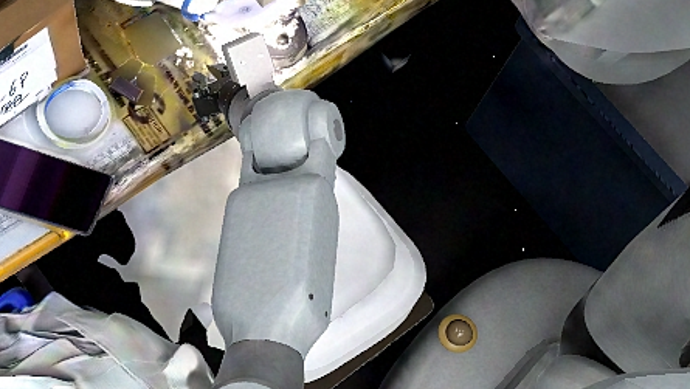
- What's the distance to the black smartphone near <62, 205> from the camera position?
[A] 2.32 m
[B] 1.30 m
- B
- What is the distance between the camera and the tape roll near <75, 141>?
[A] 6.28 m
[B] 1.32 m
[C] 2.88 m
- B
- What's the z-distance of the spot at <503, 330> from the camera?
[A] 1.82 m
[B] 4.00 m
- A
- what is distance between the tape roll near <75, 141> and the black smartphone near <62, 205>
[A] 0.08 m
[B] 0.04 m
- A
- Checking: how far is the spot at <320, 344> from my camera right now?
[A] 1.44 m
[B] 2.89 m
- A
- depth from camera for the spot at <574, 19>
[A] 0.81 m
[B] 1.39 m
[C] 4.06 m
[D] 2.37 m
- B
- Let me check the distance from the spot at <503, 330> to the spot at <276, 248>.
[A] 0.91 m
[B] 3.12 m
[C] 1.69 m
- A
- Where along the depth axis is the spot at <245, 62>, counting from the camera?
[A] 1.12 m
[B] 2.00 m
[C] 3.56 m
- A
